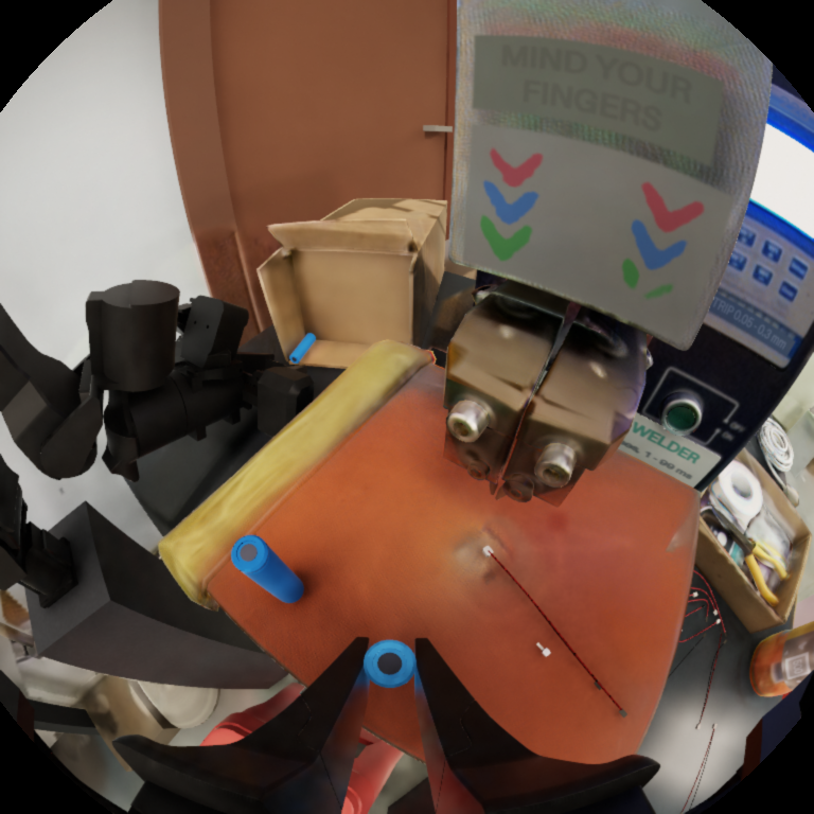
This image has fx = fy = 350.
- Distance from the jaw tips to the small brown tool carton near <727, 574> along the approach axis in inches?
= 3.6
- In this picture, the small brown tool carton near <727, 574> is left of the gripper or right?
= right
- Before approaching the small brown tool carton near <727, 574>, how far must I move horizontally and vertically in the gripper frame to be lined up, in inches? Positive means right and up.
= 11.5, -3.1
